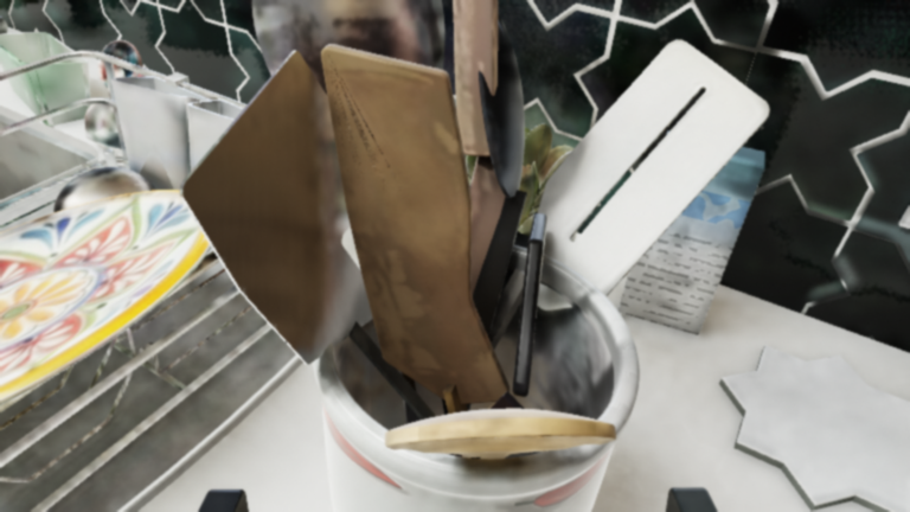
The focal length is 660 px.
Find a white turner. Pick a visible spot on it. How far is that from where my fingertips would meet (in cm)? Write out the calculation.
Where the fingertips would meet: at (457, 481), depth ≈ 14.9 cm
White turner: at (580, 177), depth ≈ 34.0 cm
Forward = object depth − fingertip depth = 34.0 − 14.9 = 19.1 cm
Right of the fingertips ≈ 6.4 cm
Down from the fingertips ≈ -9.2 cm
Total distance = √(forward² + right² + down²) = √(19.1² + 6.4² + (-9.2)²) = 22.1 cm
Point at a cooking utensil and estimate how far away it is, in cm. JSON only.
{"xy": [286, 157], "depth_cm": 21.5}
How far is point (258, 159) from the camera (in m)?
0.199
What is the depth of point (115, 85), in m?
0.531
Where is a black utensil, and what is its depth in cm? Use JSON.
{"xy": [501, 134], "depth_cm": 30.0}
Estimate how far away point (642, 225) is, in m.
0.320
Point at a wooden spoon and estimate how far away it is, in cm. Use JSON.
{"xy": [533, 426], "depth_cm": 14.5}
